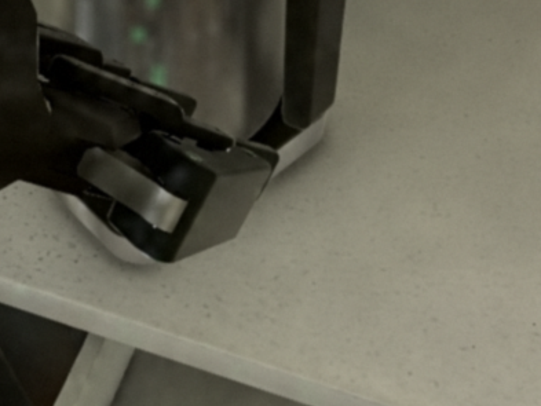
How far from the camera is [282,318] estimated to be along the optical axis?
1.375ft

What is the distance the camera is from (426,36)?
22.13 inches

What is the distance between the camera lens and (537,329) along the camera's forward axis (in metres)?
0.43

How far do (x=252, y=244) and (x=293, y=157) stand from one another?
64mm

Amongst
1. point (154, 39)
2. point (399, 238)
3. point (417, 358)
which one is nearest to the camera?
point (154, 39)

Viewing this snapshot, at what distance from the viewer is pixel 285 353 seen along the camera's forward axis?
0.41 meters

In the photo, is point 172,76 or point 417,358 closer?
point 172,76

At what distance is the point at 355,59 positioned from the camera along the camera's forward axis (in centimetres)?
54.3

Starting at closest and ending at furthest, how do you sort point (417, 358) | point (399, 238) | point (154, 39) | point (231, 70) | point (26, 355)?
point (154, 39), point (231, 70), point (417, 358), point (399, 238), point (26, 355)

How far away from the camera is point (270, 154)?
0.27 m

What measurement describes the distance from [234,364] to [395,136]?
7.62 inches

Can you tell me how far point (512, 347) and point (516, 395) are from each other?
0.093 ft

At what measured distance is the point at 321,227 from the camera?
45.7cm

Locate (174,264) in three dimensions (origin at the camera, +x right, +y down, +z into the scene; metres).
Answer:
(-0.058, 0.037, 0.433)

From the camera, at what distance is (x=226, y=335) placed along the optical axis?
0.41 meters

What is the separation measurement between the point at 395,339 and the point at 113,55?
0.22m

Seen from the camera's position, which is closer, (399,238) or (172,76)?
(172,76)

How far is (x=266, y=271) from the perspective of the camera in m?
0.44

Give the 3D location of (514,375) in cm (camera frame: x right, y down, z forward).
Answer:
(13.3, 9.5, 41.1)

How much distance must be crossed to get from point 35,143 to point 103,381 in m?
0.37

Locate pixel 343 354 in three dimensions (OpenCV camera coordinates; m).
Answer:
(0.040, 0.084, 0.410)

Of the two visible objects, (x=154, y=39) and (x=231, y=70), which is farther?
(x=231, y=70)

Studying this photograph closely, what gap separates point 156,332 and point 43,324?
0.14 metres
